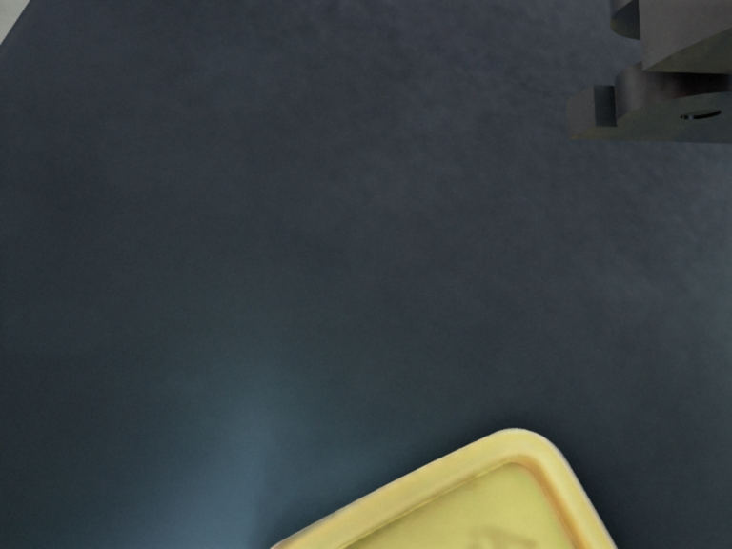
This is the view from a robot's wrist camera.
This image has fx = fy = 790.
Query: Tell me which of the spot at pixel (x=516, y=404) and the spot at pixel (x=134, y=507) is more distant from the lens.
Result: the spot at pixel (x=516, y=404)
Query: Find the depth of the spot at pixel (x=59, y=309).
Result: 15.9 cm
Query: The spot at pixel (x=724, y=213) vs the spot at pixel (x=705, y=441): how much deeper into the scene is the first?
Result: 3.6 cm
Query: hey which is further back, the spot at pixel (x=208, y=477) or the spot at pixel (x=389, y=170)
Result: the spot at pixel (x=389, y=170)
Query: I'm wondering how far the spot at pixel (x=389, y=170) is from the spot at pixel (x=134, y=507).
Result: 9.9 cm
